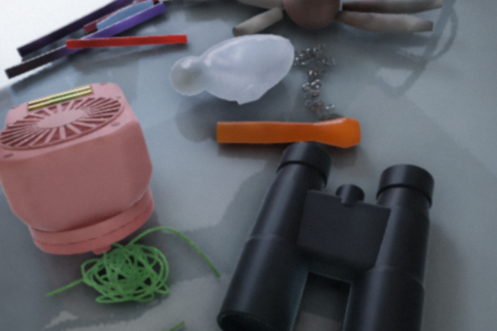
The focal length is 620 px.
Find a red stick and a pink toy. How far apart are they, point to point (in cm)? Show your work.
Red stick: at (99, 42), depth ≈ 46.1 cm
Pink toy: at (72, 165), depth ≈ 30.0 cm
Difference in the image plane ≈ 9.7 cm
Depth difference = 46.1 - 30.0 = 16.1 cm
Distance = √(difference in the image plane² + depth difference²) = √(9.7² + 16.1²) = 18.8 cm
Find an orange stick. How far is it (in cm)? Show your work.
Pixel: (274, 131)
Edge pixels: (216, 132), (360, 132)
Apparent size = 360 - 216 = 144 px
True size ≈ 9.3 cm
Distance from the camera = focal length · true size / apparent size = 620 · 9.3 / 144 = 40.0 cm
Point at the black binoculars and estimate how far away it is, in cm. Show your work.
Pixel: (370, 244)
Edge pixels: (248, 239), (425, 273)
Apparent size = √((425 - 248)² + (273 - 239)²) = 180 px
True size ≈ 9.3 cm
Distance from the camera = focal length · true size / apparent size = 620 · 9.3 / 180 = 32.0 cm
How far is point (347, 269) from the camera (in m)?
0.318
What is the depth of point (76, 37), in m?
0.483
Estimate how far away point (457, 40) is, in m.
0.477
